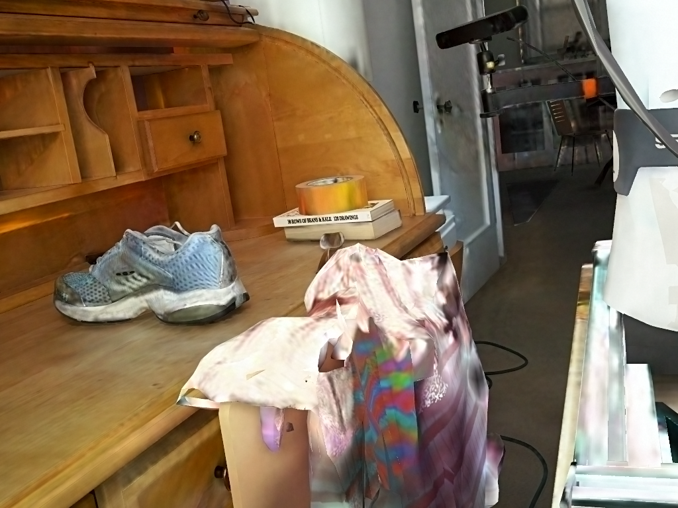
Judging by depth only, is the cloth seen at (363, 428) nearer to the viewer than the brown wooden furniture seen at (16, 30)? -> yes
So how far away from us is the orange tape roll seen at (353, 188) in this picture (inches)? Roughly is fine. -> ~46 inches
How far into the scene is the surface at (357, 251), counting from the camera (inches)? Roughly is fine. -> ~24 inches
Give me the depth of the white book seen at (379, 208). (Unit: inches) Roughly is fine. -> ~46 inches
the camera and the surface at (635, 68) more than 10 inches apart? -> yes
